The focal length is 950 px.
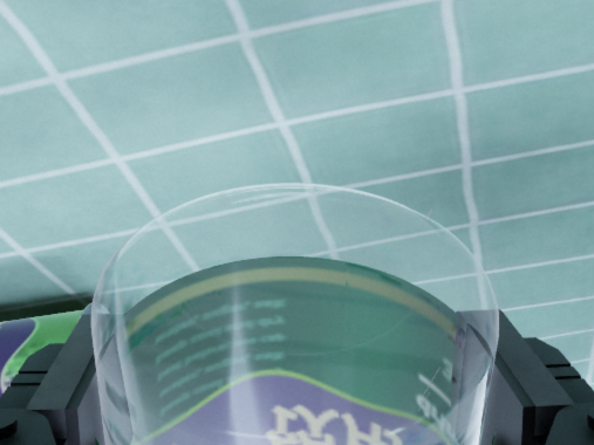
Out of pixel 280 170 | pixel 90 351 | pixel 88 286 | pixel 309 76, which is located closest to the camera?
pixel 90 351

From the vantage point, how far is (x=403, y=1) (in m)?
0.213

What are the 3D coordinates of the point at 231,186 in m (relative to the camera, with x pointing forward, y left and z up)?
(0.276, 0.019, 0.010)

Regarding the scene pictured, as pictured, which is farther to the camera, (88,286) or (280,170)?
(88,286)

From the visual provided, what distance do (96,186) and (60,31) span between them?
66 millimetres

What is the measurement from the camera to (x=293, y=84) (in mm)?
238

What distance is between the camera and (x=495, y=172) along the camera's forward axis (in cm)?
28.3

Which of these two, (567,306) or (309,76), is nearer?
(309,76)

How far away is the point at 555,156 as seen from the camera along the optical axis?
0.913 ft

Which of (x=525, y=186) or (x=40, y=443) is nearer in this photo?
(x=40, y=443)

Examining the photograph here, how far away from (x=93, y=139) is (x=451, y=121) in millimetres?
97

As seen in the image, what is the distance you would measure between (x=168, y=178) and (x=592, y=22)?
121 millimetres

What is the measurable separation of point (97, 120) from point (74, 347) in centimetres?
11.5

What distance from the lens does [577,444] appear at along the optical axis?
106 millimetres

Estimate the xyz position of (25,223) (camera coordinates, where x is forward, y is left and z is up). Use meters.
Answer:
(0.282, 0.081, 0.000)

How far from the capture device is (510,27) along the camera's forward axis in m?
0.224

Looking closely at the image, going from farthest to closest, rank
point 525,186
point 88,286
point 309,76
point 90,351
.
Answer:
point 88,286 > point 525,186 > point 309,76 > point 90,351

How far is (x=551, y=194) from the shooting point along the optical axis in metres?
0.298

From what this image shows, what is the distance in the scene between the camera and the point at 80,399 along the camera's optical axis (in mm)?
121

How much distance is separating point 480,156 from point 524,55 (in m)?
0.047

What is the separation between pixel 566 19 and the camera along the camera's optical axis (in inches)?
8.76

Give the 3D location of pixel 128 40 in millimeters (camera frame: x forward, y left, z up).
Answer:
(216, 39, 42)

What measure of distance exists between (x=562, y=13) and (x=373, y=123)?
59mm
